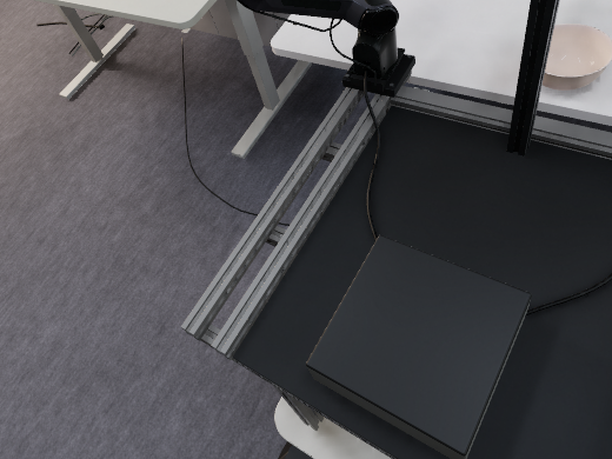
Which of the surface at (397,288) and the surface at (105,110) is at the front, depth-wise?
The surface at (397,288)
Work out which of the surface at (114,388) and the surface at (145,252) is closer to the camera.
The surface at (114,388)
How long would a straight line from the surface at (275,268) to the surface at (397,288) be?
0.22 m
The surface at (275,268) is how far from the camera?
0.92 m
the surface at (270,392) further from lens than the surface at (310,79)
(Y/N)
N
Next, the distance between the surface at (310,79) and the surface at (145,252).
1.04 m
